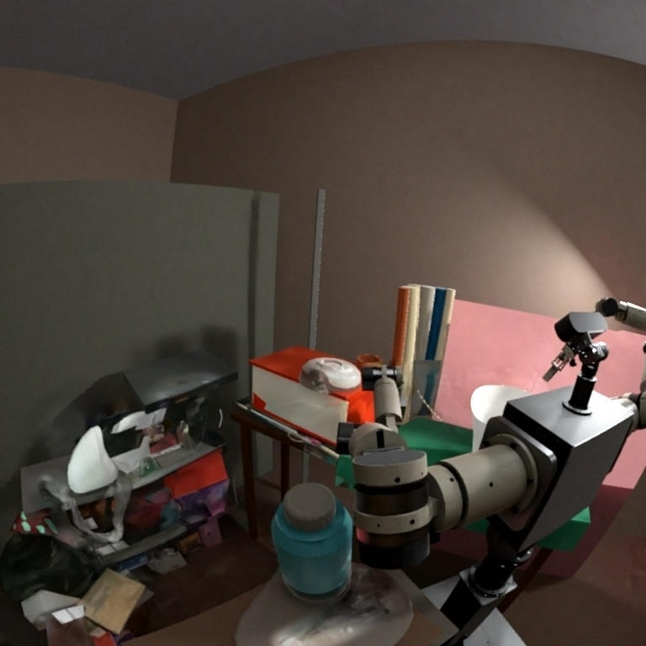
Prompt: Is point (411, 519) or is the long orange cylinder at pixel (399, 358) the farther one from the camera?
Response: The long orange cylinder at pixel (399, 358) is the more distant one.

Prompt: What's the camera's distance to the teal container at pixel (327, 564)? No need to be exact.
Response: Around 45 centimeters.

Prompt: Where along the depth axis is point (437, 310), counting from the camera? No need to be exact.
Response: The camera is 129 centimeters from point (437, 310).

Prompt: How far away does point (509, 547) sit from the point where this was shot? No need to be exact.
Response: Somewhere near 56 centimeters.

